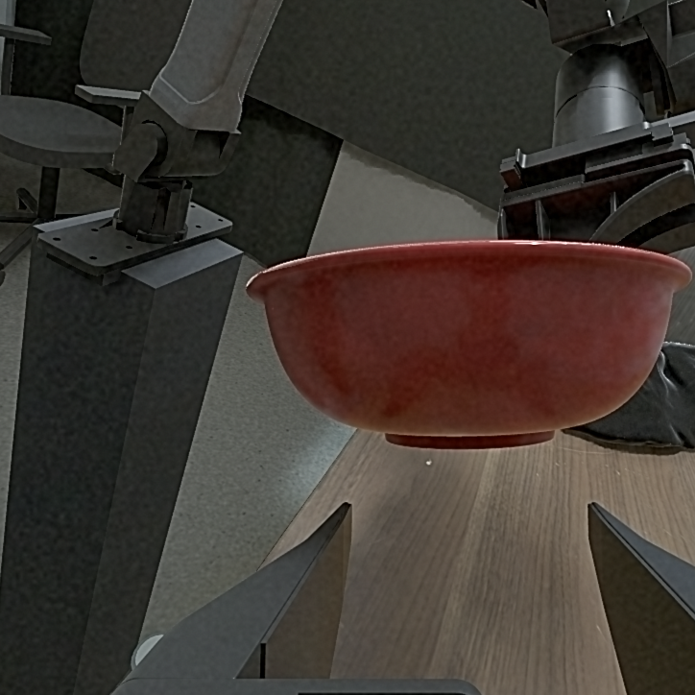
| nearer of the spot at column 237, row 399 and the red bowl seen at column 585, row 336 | The red bowl seen at column 585, row 336. |
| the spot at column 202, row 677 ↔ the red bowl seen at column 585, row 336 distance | 105 millimeters. |
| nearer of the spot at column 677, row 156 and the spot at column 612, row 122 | The spot at column 677, row 156. |
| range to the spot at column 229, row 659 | 100 millimeters. |
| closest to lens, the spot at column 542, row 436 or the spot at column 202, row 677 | The spot at column 202, row 677. |
